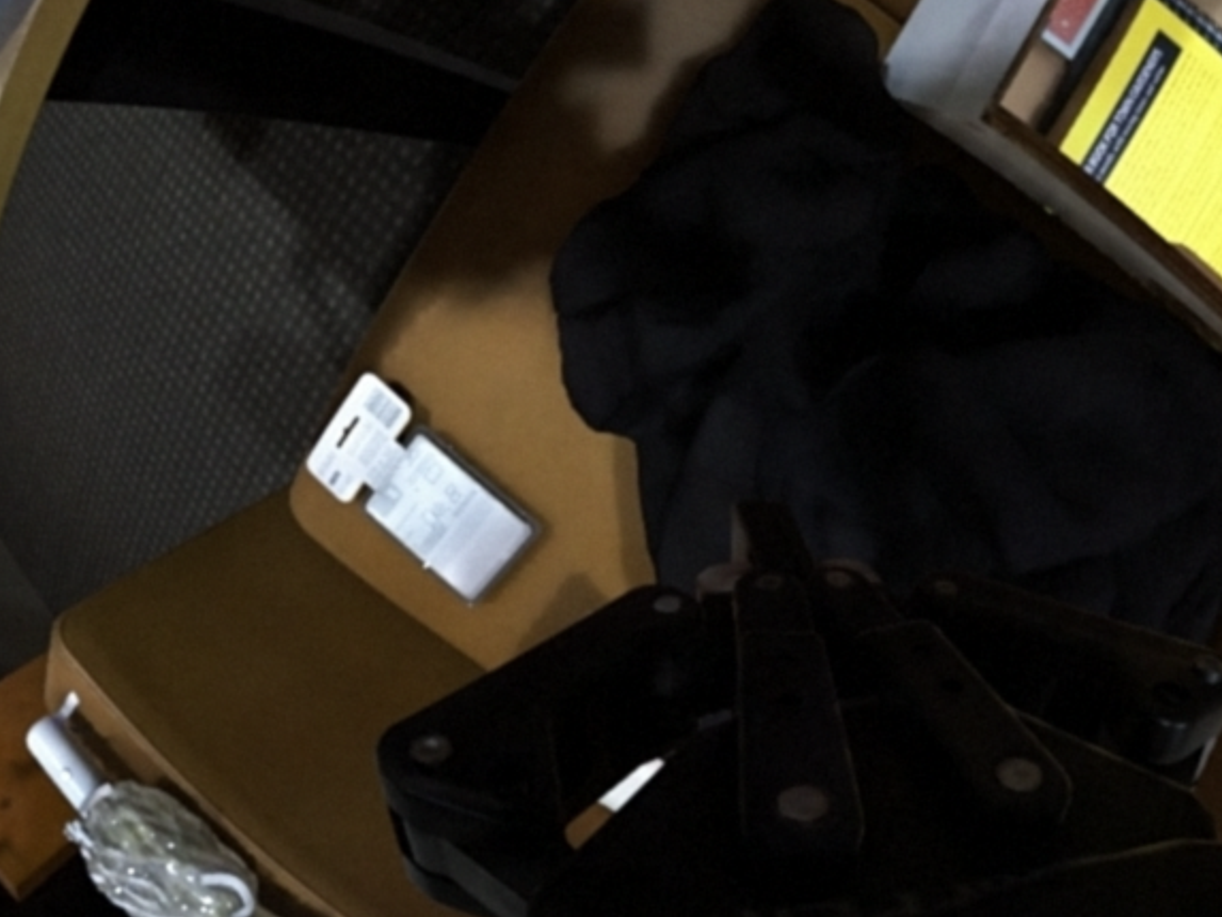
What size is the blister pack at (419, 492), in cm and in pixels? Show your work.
Actual span: about 16.8 cm
Edges: (335, 417), (507, 570)
Apparent span = sqrt((507 - 335)^2 + (570 - 417)^2) = 230 px
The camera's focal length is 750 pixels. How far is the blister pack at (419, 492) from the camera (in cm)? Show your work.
Distance from the camera = focal length * actual span / apparent span = 750 * 16.8 / 230 = 54.8 cm
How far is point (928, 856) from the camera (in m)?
0.066
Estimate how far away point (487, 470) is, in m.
0.530
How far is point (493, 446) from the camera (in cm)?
52.6
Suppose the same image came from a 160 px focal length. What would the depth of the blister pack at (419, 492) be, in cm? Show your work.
Distance from the camera = focal length * actual span / apparent span = 160 * 16.8 / 230 = 11.7 cm
